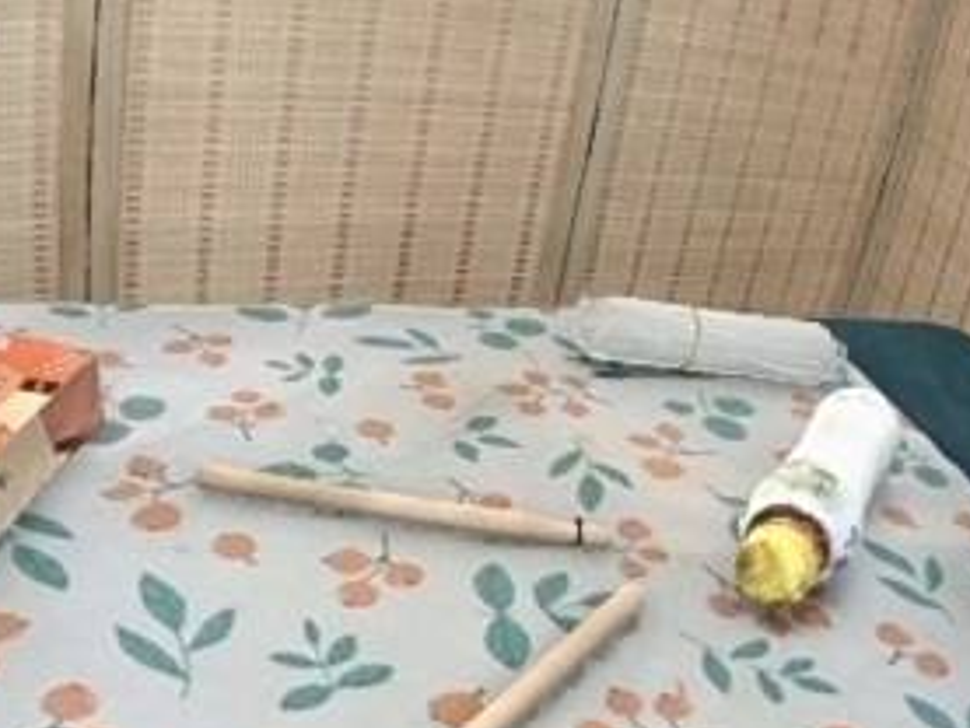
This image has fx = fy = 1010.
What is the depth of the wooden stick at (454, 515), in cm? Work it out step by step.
True span ≈ 23.9 cm
Edges: (196, 476), (612, 539)
Span in pixels = sqrt((612 - 196)^2 + (539 - 476)^2) = 421 px
Distance from the camera = focal length * true span / span in pixels = 1010 * 23.9 / 421 = 57.3 cm
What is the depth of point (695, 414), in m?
0.741
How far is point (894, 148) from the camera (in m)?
1.231
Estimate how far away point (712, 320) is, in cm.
78.5
